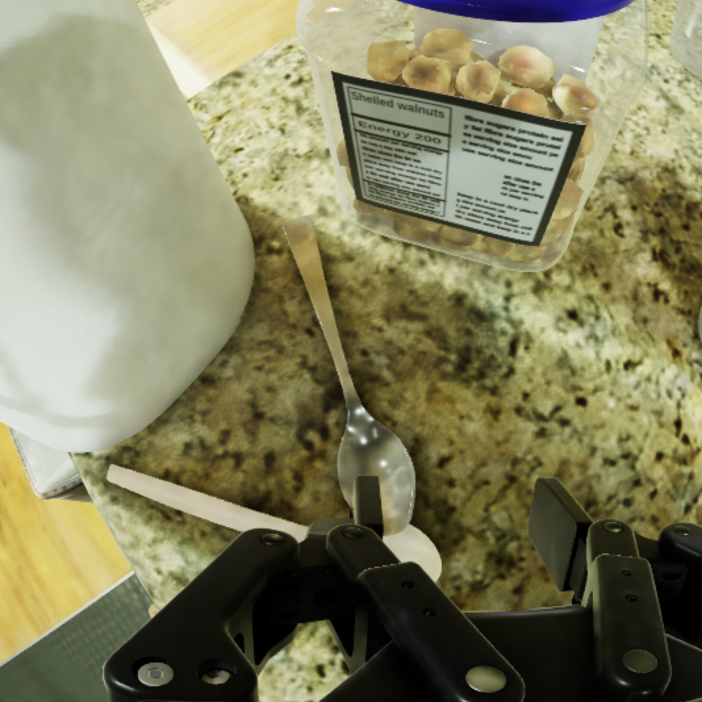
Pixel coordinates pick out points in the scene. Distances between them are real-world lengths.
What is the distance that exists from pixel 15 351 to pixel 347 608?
137mm

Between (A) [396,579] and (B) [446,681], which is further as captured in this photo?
(A) [396,579]

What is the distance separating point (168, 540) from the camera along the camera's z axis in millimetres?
236

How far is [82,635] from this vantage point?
3.670ft

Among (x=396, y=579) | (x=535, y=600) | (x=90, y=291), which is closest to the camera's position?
(x=396, y=579)

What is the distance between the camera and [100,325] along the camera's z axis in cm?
17.6

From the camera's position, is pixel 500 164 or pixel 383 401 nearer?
pixel 500 164

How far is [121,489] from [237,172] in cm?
19.3

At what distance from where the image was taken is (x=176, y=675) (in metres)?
0.07

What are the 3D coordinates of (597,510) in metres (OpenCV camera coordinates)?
(0.115, 0.075, 0.219)

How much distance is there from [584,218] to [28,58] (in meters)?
0.27

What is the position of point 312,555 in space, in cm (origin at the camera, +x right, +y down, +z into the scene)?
(-0.9, 4.7, 11.5)

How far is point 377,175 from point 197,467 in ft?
0.53

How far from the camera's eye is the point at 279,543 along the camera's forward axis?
0.11 metres

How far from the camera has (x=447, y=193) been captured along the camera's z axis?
0.21 m

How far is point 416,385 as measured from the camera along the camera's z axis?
0.811 feet

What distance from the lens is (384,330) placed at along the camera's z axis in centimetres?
25.7
